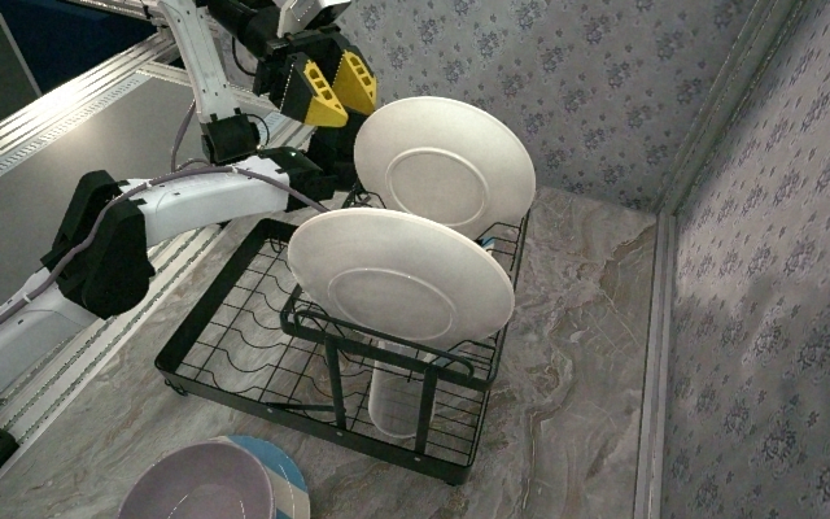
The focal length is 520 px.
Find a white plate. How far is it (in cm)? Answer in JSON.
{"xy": [464, 143], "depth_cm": 49.6}
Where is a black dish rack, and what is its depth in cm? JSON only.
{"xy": [461, 472], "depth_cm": 58.5}
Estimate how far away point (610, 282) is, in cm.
86.8
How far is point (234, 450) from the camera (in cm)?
57.6
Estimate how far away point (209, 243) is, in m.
0.89
